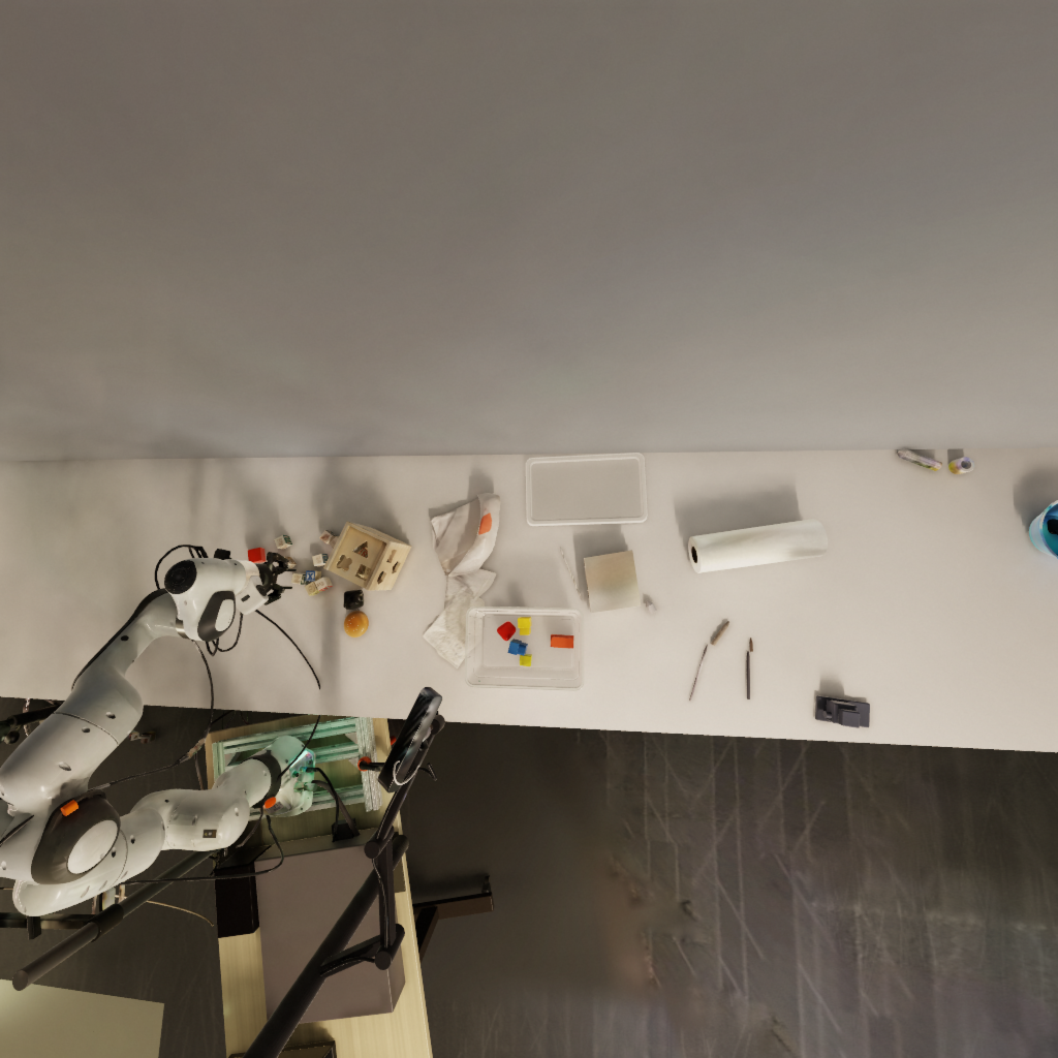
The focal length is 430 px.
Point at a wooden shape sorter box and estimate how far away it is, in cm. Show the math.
Pixel: (380, 547)
Endpoints: (336, 541), (398, 572)
Apparent span = sqrt((398 - 336)^2 + (572 - 541)^2) = 69 px
Actual span: about 19.2 cm
Depth = focal length * actual span / apparent span = 430 * 19.2 / 69 = 119.7 cm
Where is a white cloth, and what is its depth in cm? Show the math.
Pixel: (456, 597)
Endpoints: (440, 656), (472, 572)
Apparent span = sqrt((472 - 440)^2 + (656 - 572)^2) = 90 px
Actual span: about 24.9 cm
Depth = focal length * actual span / apparent span = 430 * 24.9 / 90 = 119.0 cm
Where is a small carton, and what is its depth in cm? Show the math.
Pixel: (610, 569)
Endpoints: (607, 553), (615, 609)
Apparent span = sqrt((615 - 607)^2 + (609 - 553)^2) = 57 px
Actual span: about 14.7 cm
Depth = focal length * actual span / apparent span = 430 * 14.7 / 57 = 110.9 cm
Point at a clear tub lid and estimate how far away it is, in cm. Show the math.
Pixel: (571, 491)
Endpoints: (526, 492), (645, 487)
Apparent span = sqrt((645 - 526)^2 + (492 - 487)^2) = 119 px
Actual span: about 33.8 cm
Depth = focal length * actual span / apparent span = 430 * 33.8 / 119 = 122.1 cm
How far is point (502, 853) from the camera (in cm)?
211.1
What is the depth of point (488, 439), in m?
1.14
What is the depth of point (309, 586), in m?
1.24
